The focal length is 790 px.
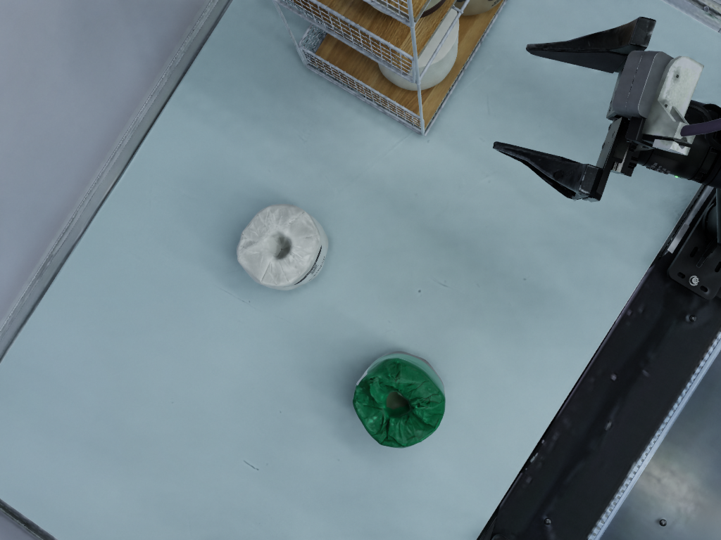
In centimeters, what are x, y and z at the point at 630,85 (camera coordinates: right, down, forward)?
(17.5, -12.0, 51.6)

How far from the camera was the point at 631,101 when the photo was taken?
51.3 cm

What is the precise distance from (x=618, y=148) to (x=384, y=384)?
49.6cm

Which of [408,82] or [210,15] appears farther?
[210,15]

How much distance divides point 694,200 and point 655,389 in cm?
26.7

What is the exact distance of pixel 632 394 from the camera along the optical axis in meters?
1.080

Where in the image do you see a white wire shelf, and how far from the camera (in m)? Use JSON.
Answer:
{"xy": [411, 24], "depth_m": 0.714}

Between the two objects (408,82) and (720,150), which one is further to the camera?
(408,82)

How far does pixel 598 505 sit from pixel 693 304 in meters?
0.302

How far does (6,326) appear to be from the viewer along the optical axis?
118.8cm

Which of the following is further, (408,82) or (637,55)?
(408,82)

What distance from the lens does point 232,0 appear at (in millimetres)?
1164

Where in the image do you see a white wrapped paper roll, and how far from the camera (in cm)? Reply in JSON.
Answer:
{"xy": [278, 248], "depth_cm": 104.8}

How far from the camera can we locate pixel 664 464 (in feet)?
3.523

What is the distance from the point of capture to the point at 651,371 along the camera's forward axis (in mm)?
1079

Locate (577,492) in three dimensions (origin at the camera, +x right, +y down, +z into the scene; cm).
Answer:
(29.5, 30.2, 107.9)

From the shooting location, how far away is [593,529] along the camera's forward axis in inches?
42.31

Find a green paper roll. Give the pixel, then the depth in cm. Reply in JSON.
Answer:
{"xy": [405, 388], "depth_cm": 98.3}

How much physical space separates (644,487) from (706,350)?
204mm

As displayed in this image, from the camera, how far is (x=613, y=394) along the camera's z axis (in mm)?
1082
